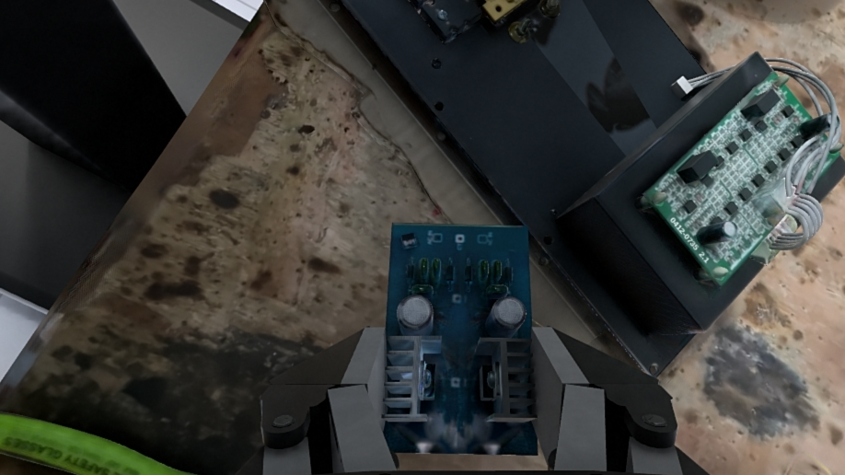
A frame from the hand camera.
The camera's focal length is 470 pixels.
The lateral offset of the green wire cutters at pixel column 72, row 446 from the gripper fingertips is 0.147 m left.
The forward offset of the green wire cutters at pixel column 72, row 446 from the gripper's fingertips along the approach axis is 0.027 m.
